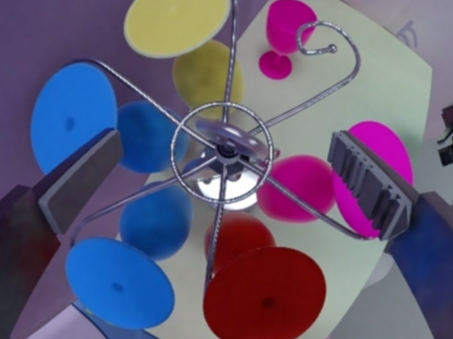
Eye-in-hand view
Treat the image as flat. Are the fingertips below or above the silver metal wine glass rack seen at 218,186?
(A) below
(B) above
(B)
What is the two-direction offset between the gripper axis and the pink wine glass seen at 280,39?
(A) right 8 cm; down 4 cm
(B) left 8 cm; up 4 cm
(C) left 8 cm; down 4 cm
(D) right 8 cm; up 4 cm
(D)
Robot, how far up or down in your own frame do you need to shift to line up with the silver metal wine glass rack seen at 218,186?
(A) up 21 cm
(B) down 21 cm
(B)
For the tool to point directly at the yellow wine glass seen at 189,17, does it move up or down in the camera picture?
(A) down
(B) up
(B)
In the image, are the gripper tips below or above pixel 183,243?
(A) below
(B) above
(B)
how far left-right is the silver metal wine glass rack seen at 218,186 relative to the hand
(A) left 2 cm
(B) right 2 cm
(A)
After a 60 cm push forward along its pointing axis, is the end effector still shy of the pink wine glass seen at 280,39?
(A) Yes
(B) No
(B)
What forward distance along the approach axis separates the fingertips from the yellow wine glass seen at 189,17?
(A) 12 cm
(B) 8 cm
(B)
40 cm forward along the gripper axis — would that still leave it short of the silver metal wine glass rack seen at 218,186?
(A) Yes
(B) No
(B)
